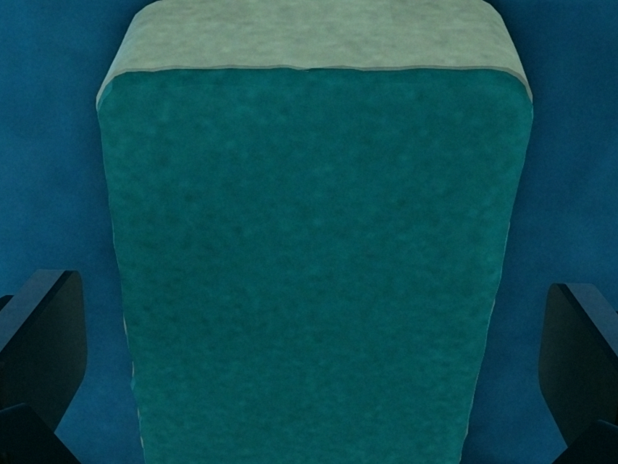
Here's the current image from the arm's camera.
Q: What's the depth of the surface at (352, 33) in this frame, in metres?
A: About 0.128 metres.
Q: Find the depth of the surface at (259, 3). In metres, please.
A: About 0.138 metres.
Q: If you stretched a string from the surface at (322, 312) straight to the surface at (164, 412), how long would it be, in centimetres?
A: Just about 4.2 centimetres.
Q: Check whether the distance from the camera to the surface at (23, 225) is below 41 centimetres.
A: yes
